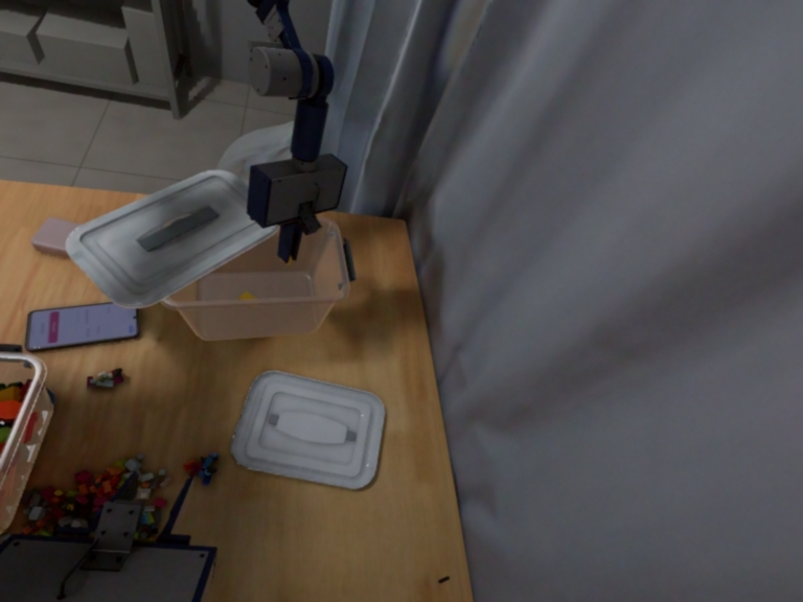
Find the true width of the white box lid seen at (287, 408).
7.0 in
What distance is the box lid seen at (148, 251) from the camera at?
28.0 in
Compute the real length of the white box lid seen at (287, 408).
10.1 in
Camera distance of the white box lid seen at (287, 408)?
31.3 in
